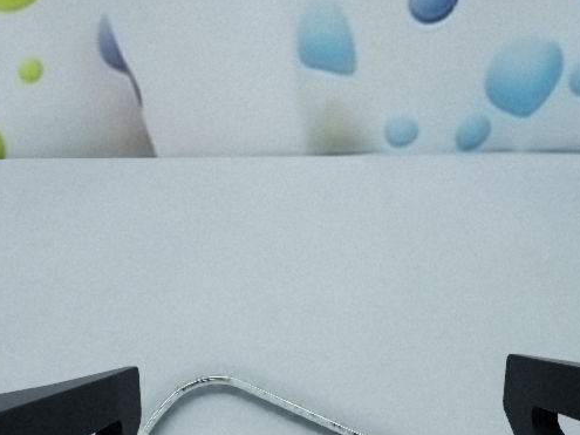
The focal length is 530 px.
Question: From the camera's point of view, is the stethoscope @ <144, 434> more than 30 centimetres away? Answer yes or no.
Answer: no

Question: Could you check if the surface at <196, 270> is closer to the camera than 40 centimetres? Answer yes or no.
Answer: yes

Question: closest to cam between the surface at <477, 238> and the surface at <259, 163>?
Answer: the surface at <477, 238>

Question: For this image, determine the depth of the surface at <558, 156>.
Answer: 42.6 centimetres

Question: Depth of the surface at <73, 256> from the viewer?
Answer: 32.8 centimetres

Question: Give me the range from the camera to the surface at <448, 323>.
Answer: 27.7 centimetres

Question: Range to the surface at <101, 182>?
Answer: 40.1 centimetres

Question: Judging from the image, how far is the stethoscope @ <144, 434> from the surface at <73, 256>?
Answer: 14.8 centimetres

